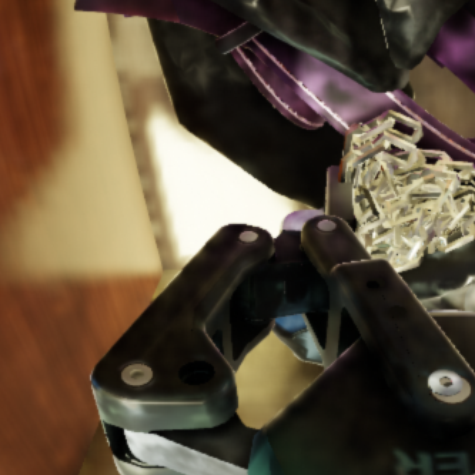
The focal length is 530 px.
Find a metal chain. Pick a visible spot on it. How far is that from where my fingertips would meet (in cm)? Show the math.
Where the fingertips would meet: pixel (416, 194), depth ≈ 17.2 cm
Metal chain: pixel (407, 218), depth ≈ 15.6 cm
Forward = object depth - fingertip depth = 15.6 - 17.2 = -1.6 cm
Right of the fingertips ≈ -0.6 cm
Down from the fingertips ≈ 0.7 cm
Distance = √(forward² + right² + down²) = √((-1.6)² + (-0.6)² + 0.7²) = 1.8 cm
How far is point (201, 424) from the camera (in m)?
0.078
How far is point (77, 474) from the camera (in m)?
0.147
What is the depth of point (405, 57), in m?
0.145
